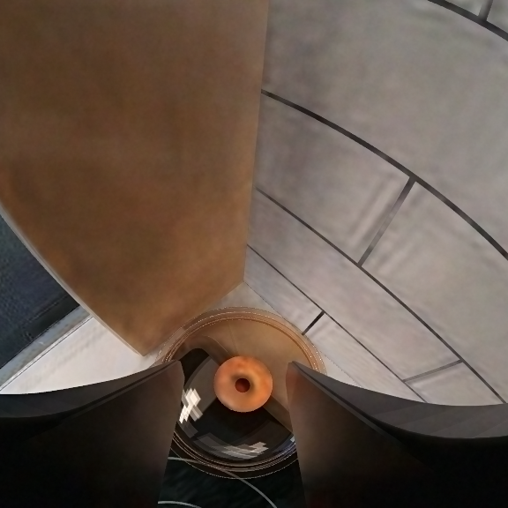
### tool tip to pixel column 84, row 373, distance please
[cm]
About 9.1 cm straight-line.

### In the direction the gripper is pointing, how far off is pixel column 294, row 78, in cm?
1.2 cm.

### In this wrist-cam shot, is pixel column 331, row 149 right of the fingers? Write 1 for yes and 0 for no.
1

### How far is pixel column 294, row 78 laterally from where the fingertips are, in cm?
1.6 cm right, roughly.

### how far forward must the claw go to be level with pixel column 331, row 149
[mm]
It's 8 mm.

